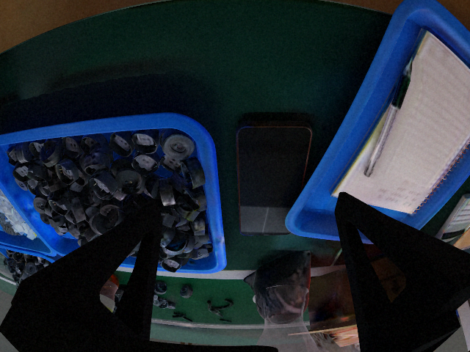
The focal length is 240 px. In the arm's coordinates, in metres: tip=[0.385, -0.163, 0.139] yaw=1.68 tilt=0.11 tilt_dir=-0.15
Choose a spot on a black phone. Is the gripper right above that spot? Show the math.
Black phone: at (287, 144)
Spot straight below the gripper: (245, 104)
Offset right in the picture ≈ 0.037 m
Offset up in the picture ≈ -0.036 m
Picture right, in the arm's axes = (cos(yaw), sin(yaw)) = (cos(1.68), sin(1.68)) = (-0.109, 0.994)
Picture up, in the arm's axes = (-sin(yaw), cos(yaw)) = (-0.994, -0.109)
Move = offset right × picture right + offset up × picture up = 0.037 × (-0.109, 0.994) + (-0.036) × (-0.994, -0.109) = (0.032, 0.041) m
New position = tip + move = (0.385, -0.163) + (0.032, 0.041) = (0.417, -0.122) m
Length of the move = √(0.032² + 0.041²) = 0.052 m
Lined up (within 0.02 m)? 0.052 ≥ 0.02, so no
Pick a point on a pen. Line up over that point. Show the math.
Pen: at (388, 124)
Spot straight below the gripper: (245, 104)
Offset right in the picture ≈ 0.130 m
Offset up in the picture ≈ -0.008 m
Picture right, in the arm's axes = (cos(yaw), sin(yaw)) = (cos(1.68), sin(1.68)) = (-0.109, 0.994)
Picture up, in the arm's axes = (-sin(yaw), cos(yaw)) = (-0.994, -0.109)
Move = offset right × picture right + offset up × picture up = 0.130 × (-0.109, 0.994) + (-0.008) × (-0.994, -0.109) = (-0.006, 0.130) m
New position = tip + move = (0.385, -0.163) + (-0.006, 0.130) = (0.379, -0.033) m
Length of the move = √((-0.006)² + 0.130²) = 0.130 m
Lined up before moving (within 0.02 m)? 0.130 ≥ 0.02, so no
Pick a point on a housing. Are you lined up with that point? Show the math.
Housing: at (38, 172)
Spot straight below the gripper: (245, 104)
Offset right in the picture ≈ -0.244 m
Offset up in the picture ≈ -0.041 m
Picture right, in the arm's axes = (cos(yaw), sin(yaw)) = (cos(1.68), sin(1.68)) = (-0.109, 0.994)
Picture up, in the arm's axes = (-sin(yaw), cos(yaw)) = (-0.994, -0.109)
Move = offset right × picture right + offset up × picture up = -0.244 × (-0.109, 0.994) + (-0.041) × (-0.994, -0.109) = (0.067, -0.238) m
New position = tip + move = (0.385, -0.163) + (0.067, -0.238) = (0.452, -0.401) m
Length of the move = √(0.067² + (-0.238)²) = 0.247 m
Lined up (within 0.02 m)? 0.247 ≥ 0.02, so no
